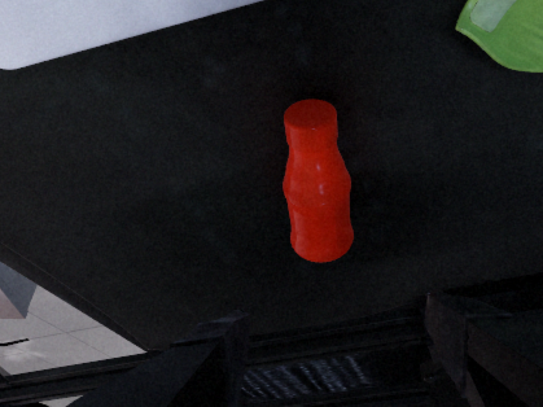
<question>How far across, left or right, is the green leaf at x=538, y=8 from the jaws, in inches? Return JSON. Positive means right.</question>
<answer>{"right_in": 2.7}</answer>
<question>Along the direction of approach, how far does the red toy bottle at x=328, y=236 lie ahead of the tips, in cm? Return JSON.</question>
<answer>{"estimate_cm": 6.1}</answer>
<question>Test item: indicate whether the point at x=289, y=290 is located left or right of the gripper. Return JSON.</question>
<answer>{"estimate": "left"}</answer>
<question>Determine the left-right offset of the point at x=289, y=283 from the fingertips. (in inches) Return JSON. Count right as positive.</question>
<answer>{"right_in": -0.8}</answer>
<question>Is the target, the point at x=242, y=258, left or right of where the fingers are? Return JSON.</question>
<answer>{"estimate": "left"}</answer>
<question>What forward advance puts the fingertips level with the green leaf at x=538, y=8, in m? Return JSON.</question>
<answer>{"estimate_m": 0.042}</answer>
